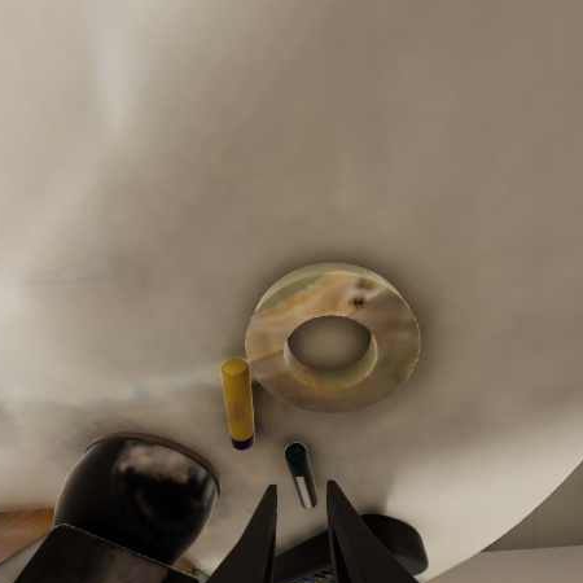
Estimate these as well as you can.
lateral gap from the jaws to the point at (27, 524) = 6.9 in left
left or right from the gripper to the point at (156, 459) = left
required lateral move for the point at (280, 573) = left
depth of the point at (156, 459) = 4.2 in
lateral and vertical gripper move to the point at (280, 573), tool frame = 0.5 in left, 4.1 in down
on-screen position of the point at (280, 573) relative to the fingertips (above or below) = below
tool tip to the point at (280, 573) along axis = 1.4 in
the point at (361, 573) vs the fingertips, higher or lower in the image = lower
